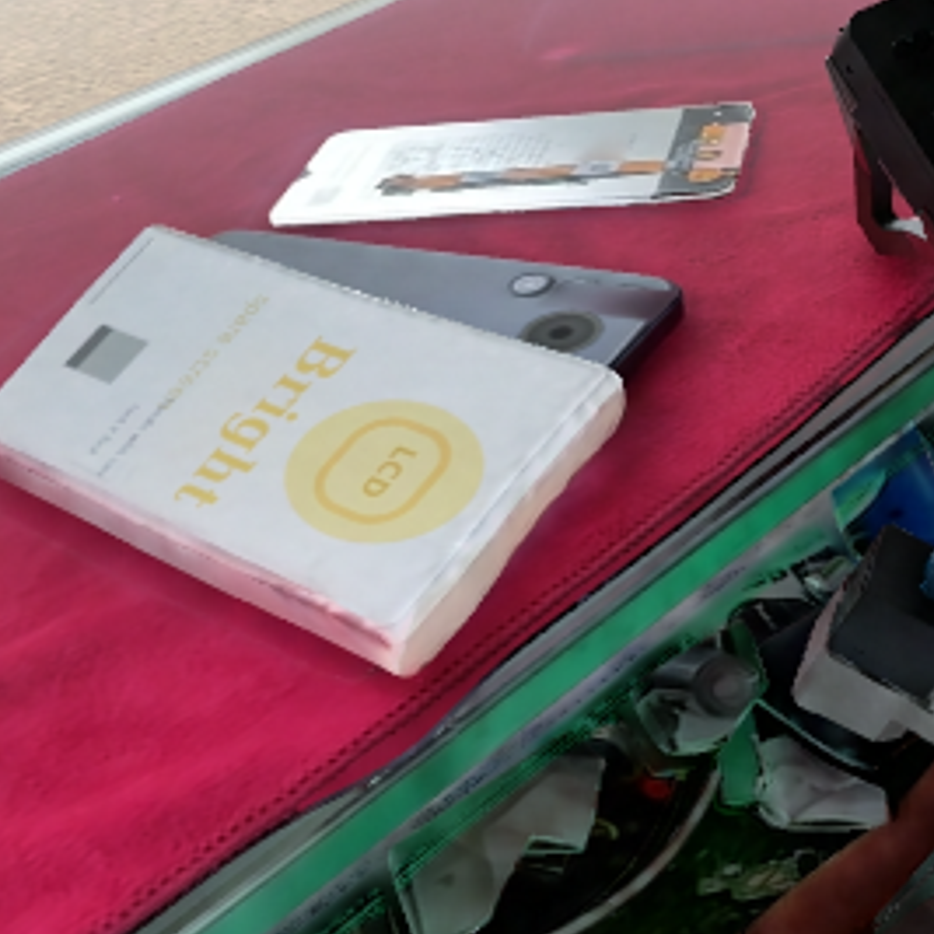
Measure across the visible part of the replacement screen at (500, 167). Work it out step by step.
Physical size ≈ 16.1 cm
Edges: (294, 183), (744, 149)
Size in pixels = sqrt((744 - 294)^2 + (183 - 149)^2) = 451 px
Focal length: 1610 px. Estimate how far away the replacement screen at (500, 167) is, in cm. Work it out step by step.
Distance from the camera = focal length * physical size / size in pixels = 1610 * 16.1 / 451 = 57.5 cm
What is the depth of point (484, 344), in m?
0.42
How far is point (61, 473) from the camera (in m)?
0.41
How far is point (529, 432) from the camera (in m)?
0.38
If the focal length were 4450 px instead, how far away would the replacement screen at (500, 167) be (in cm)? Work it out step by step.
Distance from the camera = focal length * physical size / size in pixels = 4450 * 16.1 / 451 = 158.9 cm
